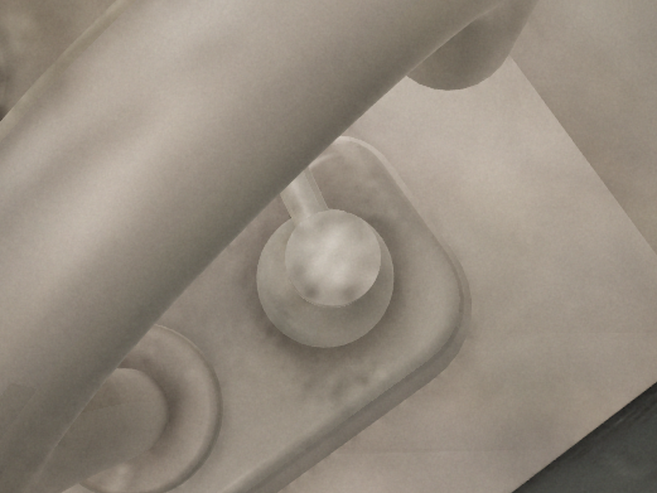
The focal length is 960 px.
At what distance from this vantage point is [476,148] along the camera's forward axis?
0.235 metres

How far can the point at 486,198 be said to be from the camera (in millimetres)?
233

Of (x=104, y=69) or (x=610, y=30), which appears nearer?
(x=104, y=69)

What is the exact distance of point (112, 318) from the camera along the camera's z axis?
6.9 centimetres

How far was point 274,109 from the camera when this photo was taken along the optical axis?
2.62 inches

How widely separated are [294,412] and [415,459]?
34 mm

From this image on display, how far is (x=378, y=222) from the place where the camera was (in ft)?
0.709

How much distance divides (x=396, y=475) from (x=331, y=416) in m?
0.026

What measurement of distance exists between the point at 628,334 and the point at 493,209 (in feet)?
0.145

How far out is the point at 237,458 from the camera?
8.18 inches

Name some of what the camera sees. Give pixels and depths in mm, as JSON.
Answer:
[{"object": "tap handle", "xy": [348, 261], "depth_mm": 170}]

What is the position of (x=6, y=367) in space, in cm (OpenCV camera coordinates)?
(-2.3, 0.9, 7.0)

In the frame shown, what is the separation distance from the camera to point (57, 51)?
285 millimetres

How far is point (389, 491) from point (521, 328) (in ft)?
0.163

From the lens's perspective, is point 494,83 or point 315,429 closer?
point 315,429

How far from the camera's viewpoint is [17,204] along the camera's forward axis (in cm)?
6.6

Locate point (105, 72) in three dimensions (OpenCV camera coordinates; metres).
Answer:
(-0.015, -0.012, 0.065)
